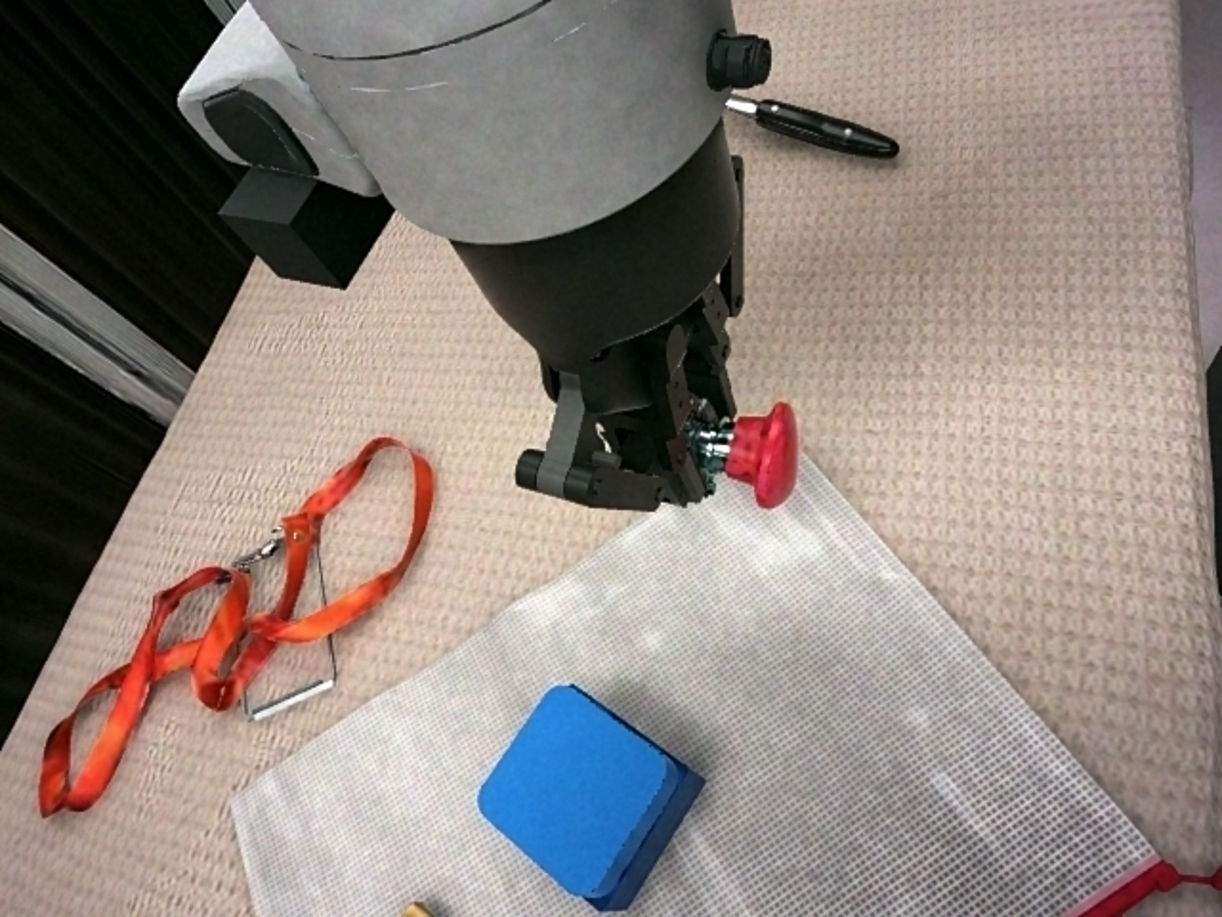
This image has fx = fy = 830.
breadth of the blue box	7.8 centimetres
the orange lanyard range from camera	44.7 centimetres
depth at the blue box	32.5 centimetres
